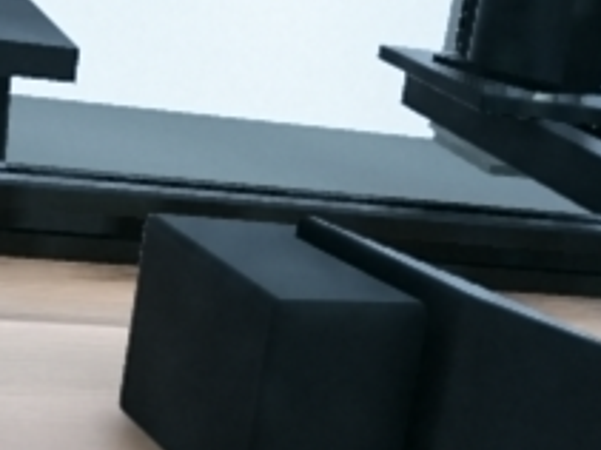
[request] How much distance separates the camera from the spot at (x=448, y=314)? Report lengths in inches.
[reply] 10.0 inches.
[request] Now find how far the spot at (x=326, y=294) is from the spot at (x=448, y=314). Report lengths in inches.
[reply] 0.8 inches.
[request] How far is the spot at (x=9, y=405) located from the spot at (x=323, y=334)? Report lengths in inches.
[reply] 2.9 inches.
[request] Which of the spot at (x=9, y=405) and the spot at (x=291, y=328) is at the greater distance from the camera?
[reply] The spot at (x=9, y=405).
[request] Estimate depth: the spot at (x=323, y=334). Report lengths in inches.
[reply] 9.8 inches.
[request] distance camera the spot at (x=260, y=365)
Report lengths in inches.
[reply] 9.8 inches.
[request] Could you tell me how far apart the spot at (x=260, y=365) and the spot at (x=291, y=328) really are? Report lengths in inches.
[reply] 0.3 inches.
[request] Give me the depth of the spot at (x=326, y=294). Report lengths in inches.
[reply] 10.0 inches.
